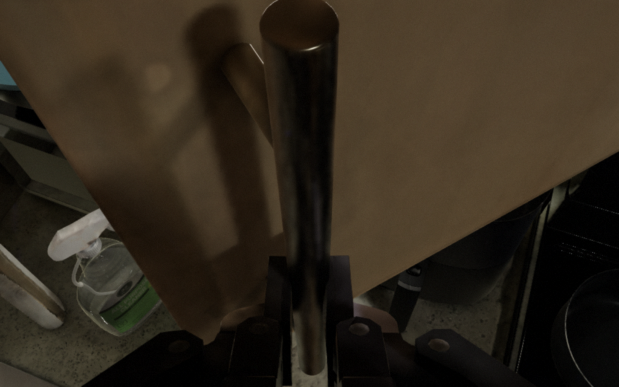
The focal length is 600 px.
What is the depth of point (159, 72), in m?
0.12
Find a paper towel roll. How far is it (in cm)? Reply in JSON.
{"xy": [23, 285], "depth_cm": 80.5}
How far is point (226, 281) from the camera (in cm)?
22.6
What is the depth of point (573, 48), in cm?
22.1
